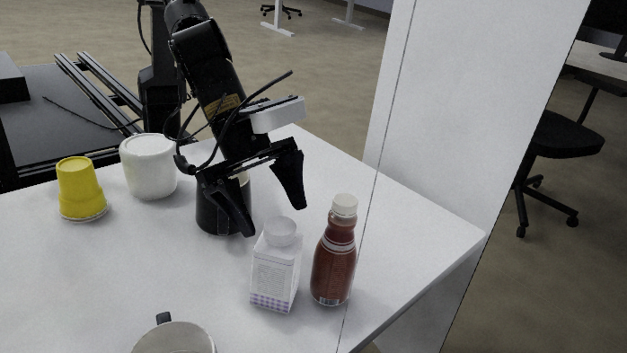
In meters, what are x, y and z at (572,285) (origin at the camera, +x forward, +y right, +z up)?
(1.743, 1.124, -0.471)

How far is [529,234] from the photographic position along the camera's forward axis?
6.628 ft

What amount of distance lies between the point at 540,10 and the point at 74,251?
770 mm

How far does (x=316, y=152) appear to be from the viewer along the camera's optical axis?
0.934 m

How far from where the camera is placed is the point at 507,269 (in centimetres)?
178.1

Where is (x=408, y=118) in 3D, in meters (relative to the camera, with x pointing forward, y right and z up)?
(0.875, 0.206, 0.127)

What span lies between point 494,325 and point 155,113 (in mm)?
1385

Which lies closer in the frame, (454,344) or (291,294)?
(291,294)

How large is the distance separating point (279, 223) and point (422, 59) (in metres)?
0.497

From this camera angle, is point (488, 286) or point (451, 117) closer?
point (451, 117)

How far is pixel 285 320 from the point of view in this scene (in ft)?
1.751

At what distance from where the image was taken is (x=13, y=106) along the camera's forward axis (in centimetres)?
110.1

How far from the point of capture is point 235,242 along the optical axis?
0.650 meters

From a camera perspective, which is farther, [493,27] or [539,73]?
[493,27]

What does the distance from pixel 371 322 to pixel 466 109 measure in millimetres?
425

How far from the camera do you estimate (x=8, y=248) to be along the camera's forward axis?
588mm

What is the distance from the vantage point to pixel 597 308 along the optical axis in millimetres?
1642
